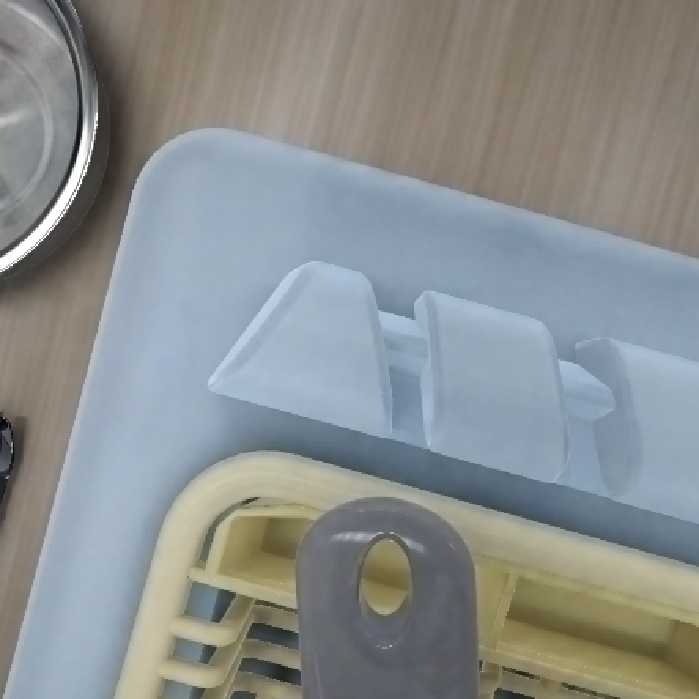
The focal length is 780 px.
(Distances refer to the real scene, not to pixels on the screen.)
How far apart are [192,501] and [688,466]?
87 mm

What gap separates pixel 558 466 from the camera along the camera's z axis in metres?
0.136

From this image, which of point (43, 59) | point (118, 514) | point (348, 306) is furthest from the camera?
point (43, 59)

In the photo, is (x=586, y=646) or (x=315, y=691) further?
(x=586, y=646)

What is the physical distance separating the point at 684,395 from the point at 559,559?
3.7 cm

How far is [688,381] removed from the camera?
5.10 inches

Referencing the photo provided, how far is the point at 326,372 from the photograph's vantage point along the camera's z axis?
0.131 meters

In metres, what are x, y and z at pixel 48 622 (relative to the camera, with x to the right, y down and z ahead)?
(-0.059, 0.053, 0.150)

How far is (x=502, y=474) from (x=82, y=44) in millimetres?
151

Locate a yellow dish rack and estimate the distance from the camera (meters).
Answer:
[655,649], 0.181 meters

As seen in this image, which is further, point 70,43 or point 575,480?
point 70,43

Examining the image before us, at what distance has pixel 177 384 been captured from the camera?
149 millimetres

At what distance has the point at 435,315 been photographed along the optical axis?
130 millimetres

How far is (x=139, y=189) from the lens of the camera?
0.490 ft

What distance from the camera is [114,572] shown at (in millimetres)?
149

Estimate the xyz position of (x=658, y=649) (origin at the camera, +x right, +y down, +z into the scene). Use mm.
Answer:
(73, 71, 181)

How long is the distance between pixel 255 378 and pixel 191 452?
2.5 centimetres

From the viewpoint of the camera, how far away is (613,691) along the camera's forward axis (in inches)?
5.58
